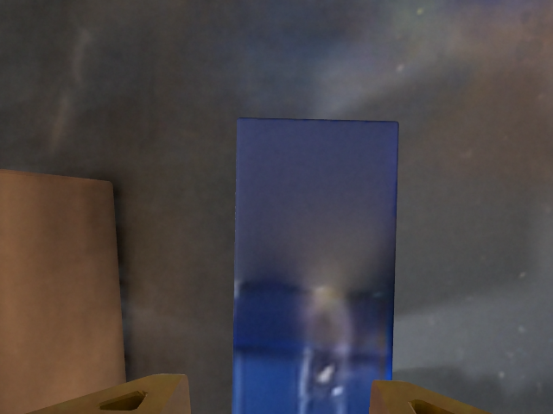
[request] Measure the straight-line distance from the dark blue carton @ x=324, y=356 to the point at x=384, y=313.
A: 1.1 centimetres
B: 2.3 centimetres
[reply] B: 2.3 centimetres
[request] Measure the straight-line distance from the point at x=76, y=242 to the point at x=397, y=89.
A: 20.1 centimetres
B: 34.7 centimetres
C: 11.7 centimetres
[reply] A: 20.1 centimetres
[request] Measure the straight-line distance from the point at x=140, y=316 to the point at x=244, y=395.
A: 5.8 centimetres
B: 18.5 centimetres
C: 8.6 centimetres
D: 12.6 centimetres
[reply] B: 18.5 centimetres
